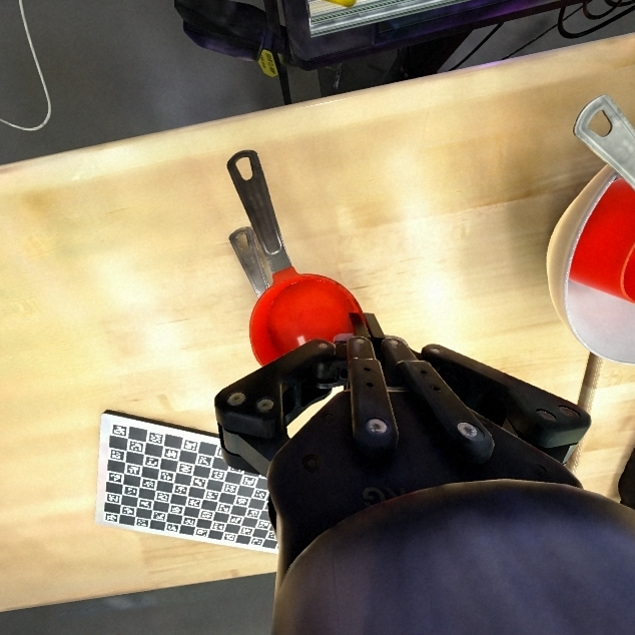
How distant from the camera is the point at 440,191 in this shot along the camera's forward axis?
0.715 ft

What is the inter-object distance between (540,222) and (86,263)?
40.9 cm

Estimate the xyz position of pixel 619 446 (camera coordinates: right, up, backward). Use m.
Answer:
(0.398, -0.170, -0.335)

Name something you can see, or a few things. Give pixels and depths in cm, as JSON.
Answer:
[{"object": "red container", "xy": [307, 303], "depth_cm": 18.8}]

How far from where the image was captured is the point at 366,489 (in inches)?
2.36

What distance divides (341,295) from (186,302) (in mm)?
155

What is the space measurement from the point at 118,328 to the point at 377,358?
0.846 feet

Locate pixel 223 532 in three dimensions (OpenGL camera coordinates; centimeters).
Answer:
(-13.3, -30.6, -36.3)

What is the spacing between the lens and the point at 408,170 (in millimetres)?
211

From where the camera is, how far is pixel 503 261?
0.242 m

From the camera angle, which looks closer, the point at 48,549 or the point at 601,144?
the point at 601,144

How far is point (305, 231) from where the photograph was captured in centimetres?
22.6

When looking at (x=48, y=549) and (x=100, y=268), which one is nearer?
(x=100, y=268)

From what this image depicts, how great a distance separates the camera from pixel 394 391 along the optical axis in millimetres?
95

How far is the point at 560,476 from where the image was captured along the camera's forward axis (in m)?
0.066

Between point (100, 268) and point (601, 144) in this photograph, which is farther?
point (100, 268)

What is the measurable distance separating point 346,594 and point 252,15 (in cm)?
38.8

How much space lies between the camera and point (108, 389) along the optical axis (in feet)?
0.915
